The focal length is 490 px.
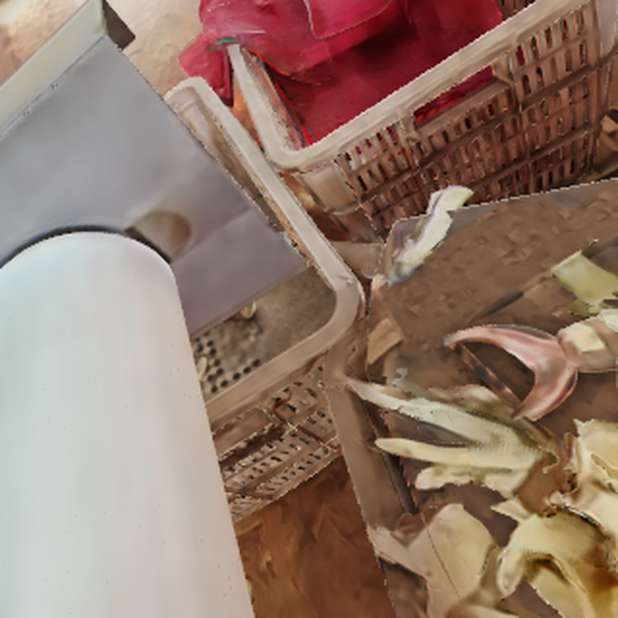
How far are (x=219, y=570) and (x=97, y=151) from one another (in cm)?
18.1

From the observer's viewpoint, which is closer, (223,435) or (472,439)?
(472,439)

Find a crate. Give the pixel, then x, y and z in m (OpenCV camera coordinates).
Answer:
(516, 124), at (0.212, -0.203, 0.571)

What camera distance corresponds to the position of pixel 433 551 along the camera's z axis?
0.302 m

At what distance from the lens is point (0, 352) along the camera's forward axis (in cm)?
19.6

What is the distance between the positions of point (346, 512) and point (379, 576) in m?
0.070

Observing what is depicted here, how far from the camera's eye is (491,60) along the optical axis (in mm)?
478

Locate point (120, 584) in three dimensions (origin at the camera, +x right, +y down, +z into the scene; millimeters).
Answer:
(-58, 82, 142)

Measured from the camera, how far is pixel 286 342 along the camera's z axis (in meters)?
0.729

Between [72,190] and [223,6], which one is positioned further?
[223,6]

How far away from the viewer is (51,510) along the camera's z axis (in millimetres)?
150

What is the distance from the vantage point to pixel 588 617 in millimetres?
267

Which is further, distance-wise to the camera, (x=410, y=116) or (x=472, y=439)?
(x=410, y=116)

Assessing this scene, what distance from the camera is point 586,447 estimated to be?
27.5cm

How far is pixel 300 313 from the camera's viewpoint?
741 millimetres

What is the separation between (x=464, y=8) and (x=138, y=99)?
649 mm

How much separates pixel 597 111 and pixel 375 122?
0.259m

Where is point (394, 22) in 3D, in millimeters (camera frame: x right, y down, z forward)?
(111, -408, 701)
